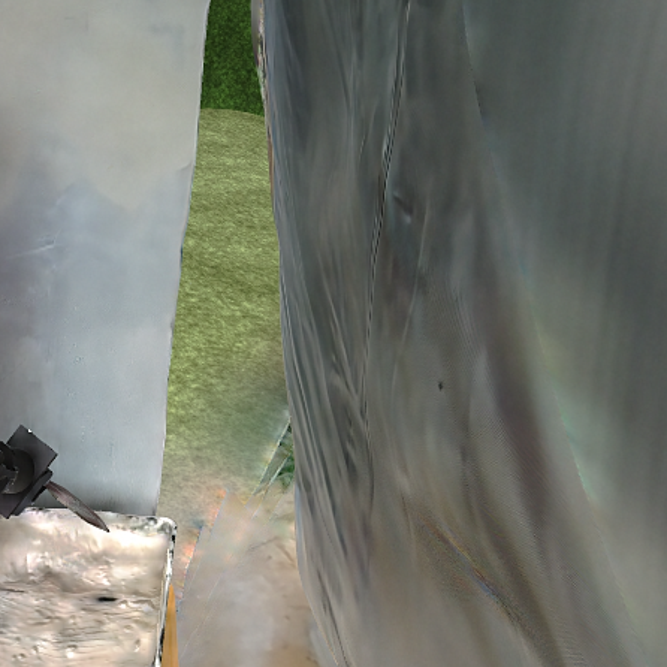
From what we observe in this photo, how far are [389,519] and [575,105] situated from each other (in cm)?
69.3

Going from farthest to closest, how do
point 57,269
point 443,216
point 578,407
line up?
1. point 57,269
2. point 443,216
3. point 578,407

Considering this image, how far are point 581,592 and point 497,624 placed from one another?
278 millimetres

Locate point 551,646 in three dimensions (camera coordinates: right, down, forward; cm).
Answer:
(19.7, 28.4, 87.8)

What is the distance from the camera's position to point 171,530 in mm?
1420

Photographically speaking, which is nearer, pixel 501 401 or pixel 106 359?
pixel 501 401

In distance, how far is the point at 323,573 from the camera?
1.704 metres

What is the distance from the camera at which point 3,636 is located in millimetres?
1231

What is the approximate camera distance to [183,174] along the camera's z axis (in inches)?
53.53

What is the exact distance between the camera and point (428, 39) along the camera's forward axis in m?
0.838

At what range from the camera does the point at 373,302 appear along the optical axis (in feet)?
3.493

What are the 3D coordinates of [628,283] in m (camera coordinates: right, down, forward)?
(0.190, -0.032, 0.625)

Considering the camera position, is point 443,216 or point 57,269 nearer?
point 443,216

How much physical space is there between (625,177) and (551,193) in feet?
0.286

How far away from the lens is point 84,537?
1.404 meters

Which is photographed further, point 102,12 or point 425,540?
point 102,12

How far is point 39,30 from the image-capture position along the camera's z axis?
121.6 centimetres

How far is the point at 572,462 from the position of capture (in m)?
0.729

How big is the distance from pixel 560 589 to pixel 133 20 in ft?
2.924

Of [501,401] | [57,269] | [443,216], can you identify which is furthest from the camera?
[57,269]

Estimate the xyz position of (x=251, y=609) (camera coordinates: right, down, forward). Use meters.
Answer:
(-0.188, 0.637, 2.216)

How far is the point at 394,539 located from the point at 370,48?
0.601 metres

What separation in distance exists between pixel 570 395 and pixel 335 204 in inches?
22.06
